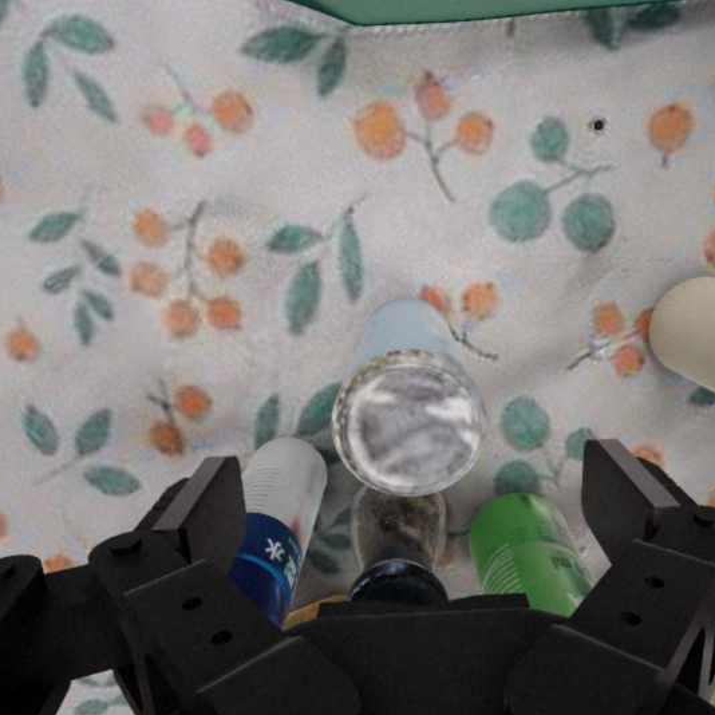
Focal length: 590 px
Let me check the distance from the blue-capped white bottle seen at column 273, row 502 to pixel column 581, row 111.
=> 25.7 cm.
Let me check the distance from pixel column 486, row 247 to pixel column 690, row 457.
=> 18.5 cm.
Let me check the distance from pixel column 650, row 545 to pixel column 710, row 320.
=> 23.1 cm.
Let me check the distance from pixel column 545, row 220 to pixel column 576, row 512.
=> 18.4 cm.
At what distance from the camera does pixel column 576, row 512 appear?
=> 36.5 cm.
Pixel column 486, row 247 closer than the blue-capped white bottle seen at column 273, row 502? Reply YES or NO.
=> NO.
